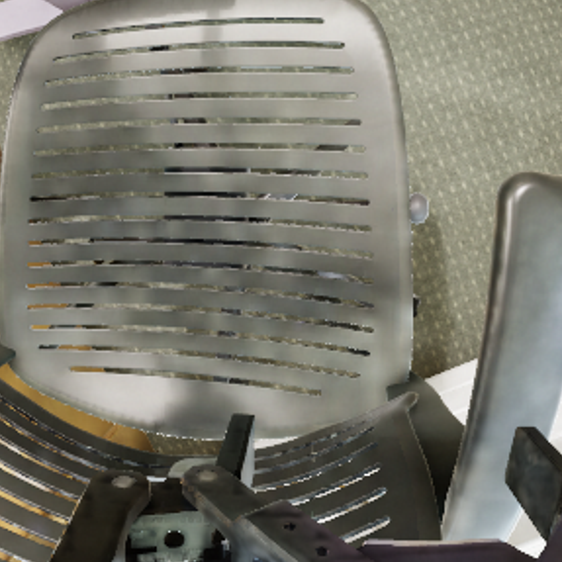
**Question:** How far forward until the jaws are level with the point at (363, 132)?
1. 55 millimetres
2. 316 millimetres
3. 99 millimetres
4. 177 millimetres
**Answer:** 2.

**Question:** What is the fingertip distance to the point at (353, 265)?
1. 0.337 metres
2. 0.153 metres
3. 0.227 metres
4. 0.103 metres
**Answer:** 1.

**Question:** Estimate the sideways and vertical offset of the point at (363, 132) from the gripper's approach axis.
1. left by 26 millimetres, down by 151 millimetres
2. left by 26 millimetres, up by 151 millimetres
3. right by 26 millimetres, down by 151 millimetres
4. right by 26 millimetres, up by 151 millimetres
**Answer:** 4.

